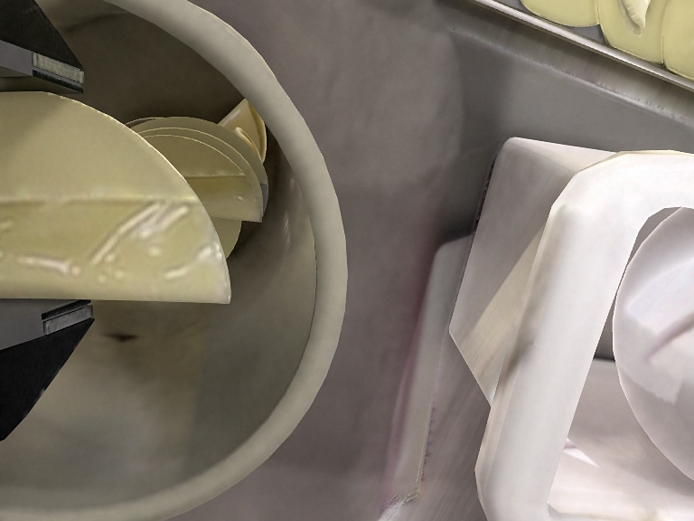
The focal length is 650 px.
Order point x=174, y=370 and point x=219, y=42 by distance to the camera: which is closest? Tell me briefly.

Between point x=174, y=370 and point x=219, y=42, the one that comes first in depth is point x=219, y=42.

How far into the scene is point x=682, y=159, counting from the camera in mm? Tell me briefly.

From the viewpoint of this photo, point x=682, y=159 is 242 millimetres away.

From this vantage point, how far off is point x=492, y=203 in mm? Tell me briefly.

Relative to the camera, point x=492, y=203 sits at a depth of 408 millimetres.

